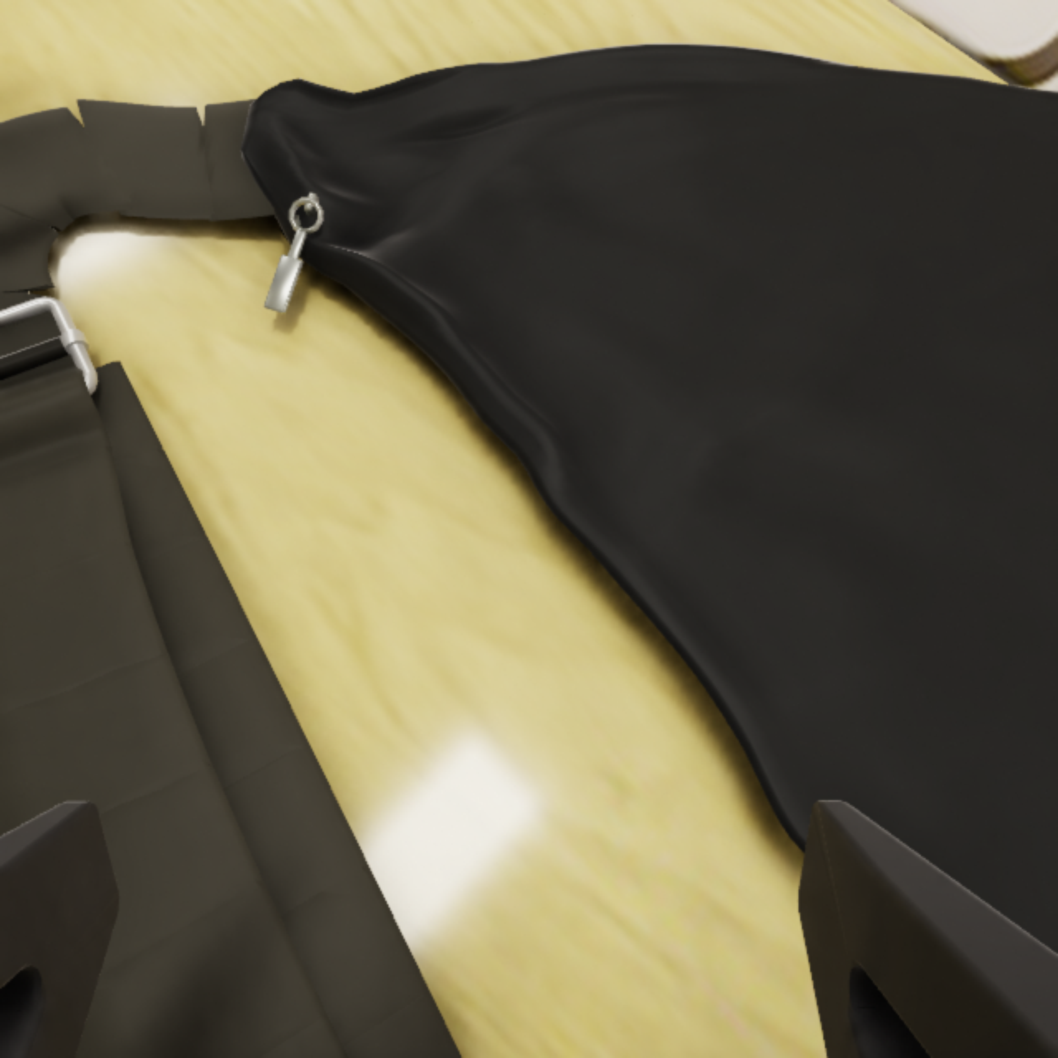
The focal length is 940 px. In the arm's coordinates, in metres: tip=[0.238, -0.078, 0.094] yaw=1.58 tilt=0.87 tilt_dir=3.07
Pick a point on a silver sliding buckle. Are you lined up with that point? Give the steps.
Silver sliding buckle: at (33, 354)
Spot straight below the gripper: (444, 895)
Offset right in the image ~ -0.091 m
Offset up in the image ~ 0.106 m
Image right, in the arm's axes = (cos(yaw), sin(yaw)) = (cos(1.58), sin(1.58)) = (-0.009, 1.000)
Image up, in the arm's axes = (-sin(yaw), cos(yaw)) = (-1.000, -0.009)
Move = offset right * image right + offset up * image up = -0.091 * (-0.009, 1.000) + 0.106 * (-1.000, -0.009) = (-0.105, -0.092) m
Target = tip + move = (0.238, -0.078) + (-0.105, -0.092) = (0.133, -0.170) m
Distance to move = sqrt((-0.105)**2 + (-0.092)**2) = 0.140 m
Lined up (within 0.02 m)? 0.140 >= 0.02, so no
